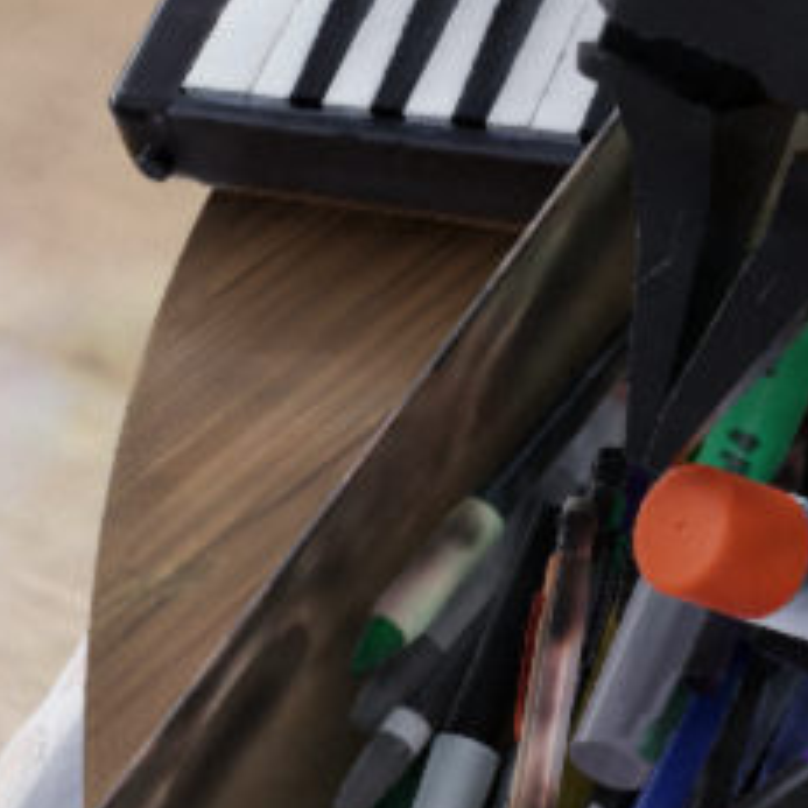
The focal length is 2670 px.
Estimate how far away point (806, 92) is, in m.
0.398
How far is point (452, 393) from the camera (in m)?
0.530
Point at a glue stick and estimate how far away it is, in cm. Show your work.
Position in the image: (732, 554)
Edge pixels: (740, 618), (783, 490)
Apparent size = √((783 − 740)² + (618 − 490)²) = 135 px
Physical size ≈ 2.6 cm
Depth = focal length × physical size / apparent size = 2670 × 2.6 / 135 = 51.4 cm
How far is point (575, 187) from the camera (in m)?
0.541
